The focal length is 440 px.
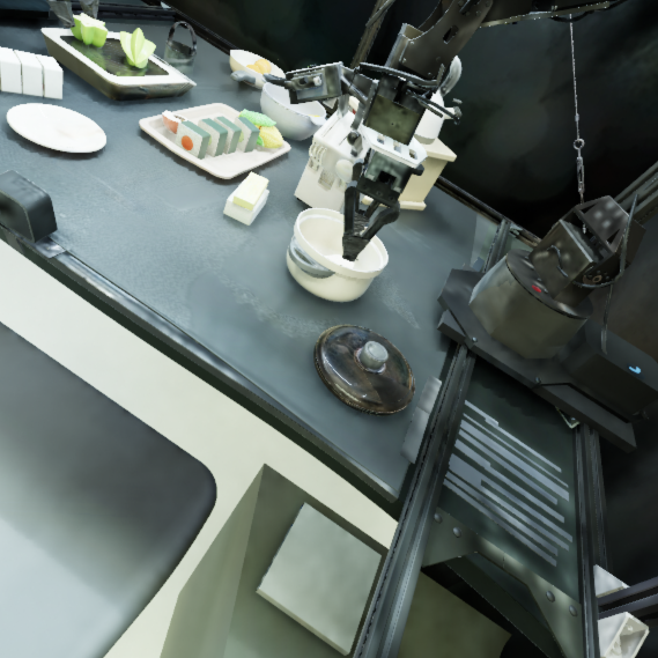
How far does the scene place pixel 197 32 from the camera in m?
0.989

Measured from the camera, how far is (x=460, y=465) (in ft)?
1.405

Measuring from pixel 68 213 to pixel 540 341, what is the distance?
53.8 cm

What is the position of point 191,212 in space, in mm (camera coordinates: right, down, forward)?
(-165, -139, 529)

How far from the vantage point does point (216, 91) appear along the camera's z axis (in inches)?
32.14

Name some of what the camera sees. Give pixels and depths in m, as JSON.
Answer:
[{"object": "pot lid", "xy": [353, 367], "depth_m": 0.435}, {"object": "rectangular kitchenware", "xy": [163, 83], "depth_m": 0.665}, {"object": "plate", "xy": [90, 138], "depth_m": 0.539}]

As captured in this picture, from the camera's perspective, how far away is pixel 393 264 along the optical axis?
647 mm

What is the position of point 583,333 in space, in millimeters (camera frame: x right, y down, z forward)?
(323, 6, 566)

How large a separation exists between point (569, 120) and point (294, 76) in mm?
674

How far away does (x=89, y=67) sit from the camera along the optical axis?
0.604 meters

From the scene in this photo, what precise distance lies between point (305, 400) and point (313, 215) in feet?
0.809

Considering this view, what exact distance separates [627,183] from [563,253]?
47.0 cm

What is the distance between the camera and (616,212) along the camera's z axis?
1.591 feet

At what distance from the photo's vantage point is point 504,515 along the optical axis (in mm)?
408

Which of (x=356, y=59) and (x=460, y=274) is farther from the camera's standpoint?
(x=356, y=59)

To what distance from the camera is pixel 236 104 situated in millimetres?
814

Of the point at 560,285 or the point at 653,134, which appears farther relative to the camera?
the point at 653,134

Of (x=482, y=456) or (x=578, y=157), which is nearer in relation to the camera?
(x=482, y=456)
